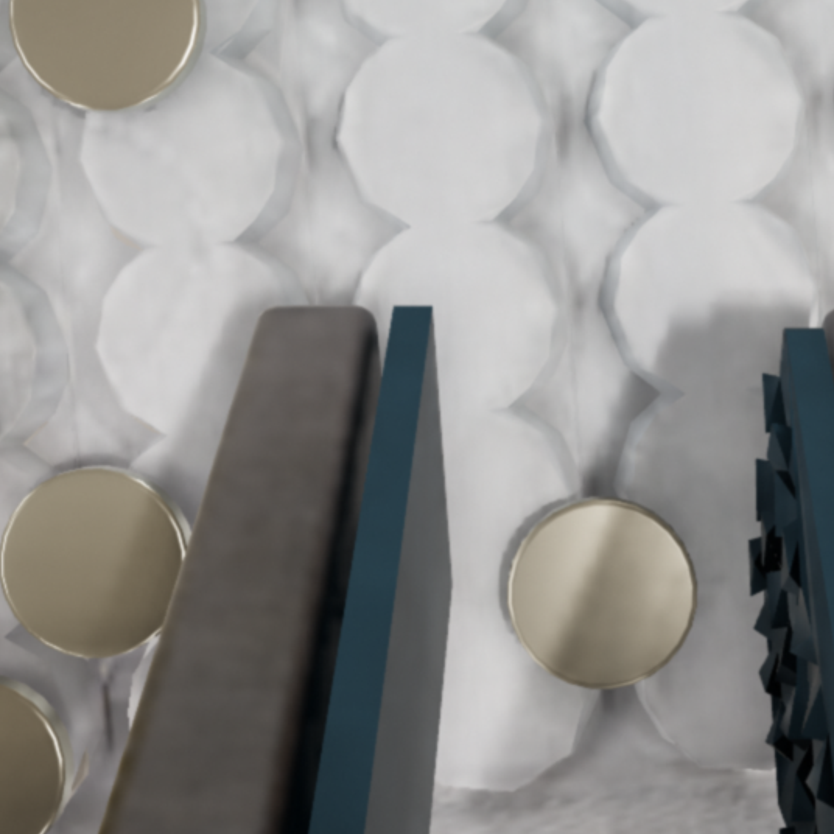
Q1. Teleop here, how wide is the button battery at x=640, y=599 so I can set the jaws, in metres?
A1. 0.011 m

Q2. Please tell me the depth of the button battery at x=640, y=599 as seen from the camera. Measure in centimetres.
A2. 10.0 cm

